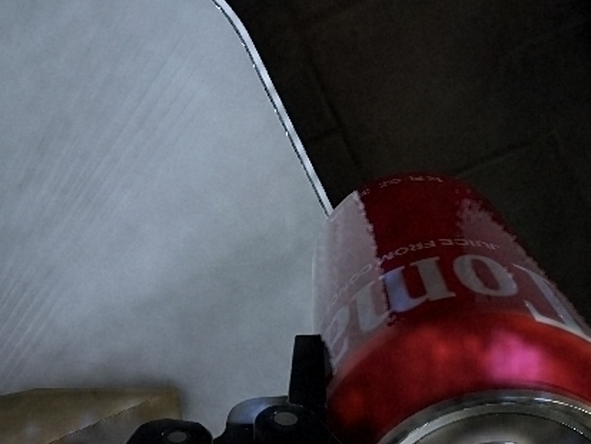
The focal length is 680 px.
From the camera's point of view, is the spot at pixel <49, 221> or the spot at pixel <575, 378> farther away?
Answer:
the spot at pixel <49, 221>
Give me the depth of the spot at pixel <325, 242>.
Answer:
~20.5 centimeters
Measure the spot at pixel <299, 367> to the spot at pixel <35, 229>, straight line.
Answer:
~28.0 centimeters
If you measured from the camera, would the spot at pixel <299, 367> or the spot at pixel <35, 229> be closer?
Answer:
the spot at pixel <299, 367>
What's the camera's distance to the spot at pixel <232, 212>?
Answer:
~37.5 centimeters
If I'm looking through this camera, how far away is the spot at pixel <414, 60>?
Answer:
~104.7 centimeters
